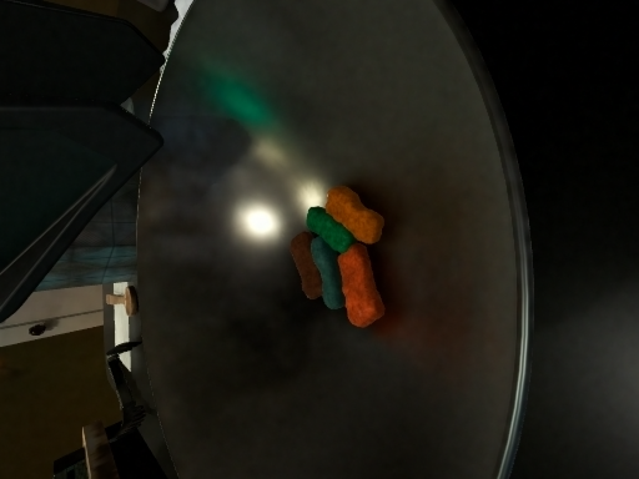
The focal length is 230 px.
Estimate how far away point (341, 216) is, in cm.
8.8
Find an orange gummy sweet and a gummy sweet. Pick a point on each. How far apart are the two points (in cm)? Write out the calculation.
Orange gummy sweet: pixel (366, 223), depth ≈ 7.9 cm
Gummy sweet: pixel (361, 288), depth ≈ 7.8 cm
Difference in the image plane ≈ 2.2 cm
Depth difference = 7.9 - 7.8 = 0.1 cm
Straight-line distance = √(difference in the image plane² + depth difference²) = √(2.2² + 0.1²) = 2.2 cm
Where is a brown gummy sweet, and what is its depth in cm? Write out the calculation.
Location: (310, 286)
Edge pixels: (299, 233), (314, 299)
Apparent size = √((314 - 299)² + (299 - 233)²) = 68 px
Physical size ≈ 3.0 cm
Depth = focal length · physical size / apparent size = 230 · 3.0 / 68 = 10.1 cm
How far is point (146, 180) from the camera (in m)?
0.092
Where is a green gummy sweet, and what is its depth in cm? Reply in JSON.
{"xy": [332, 232], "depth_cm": 9.2}
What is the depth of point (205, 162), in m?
0.099
